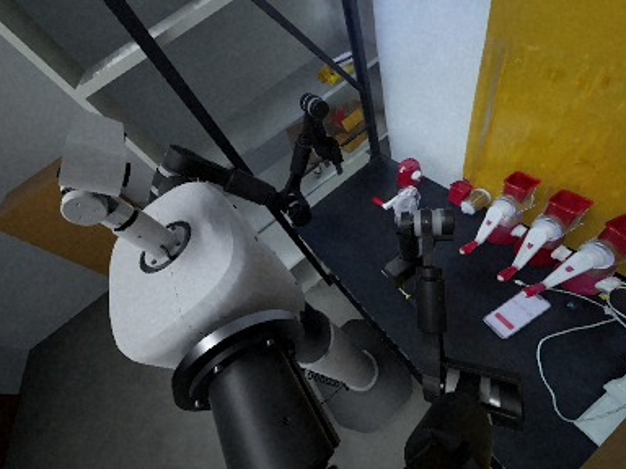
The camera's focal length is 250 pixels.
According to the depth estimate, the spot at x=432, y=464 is 24.3 cm from the camera.
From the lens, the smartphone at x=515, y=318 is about 70.6 cm away.
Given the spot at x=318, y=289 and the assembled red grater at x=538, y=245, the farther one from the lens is the spot at x=318, y=289.
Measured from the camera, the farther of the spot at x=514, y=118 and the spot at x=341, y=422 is the spot at x=341, y=422.
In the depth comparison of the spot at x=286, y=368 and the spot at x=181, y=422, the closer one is the spot at x=286, y=368.
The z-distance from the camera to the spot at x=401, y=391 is 128.0 cm.
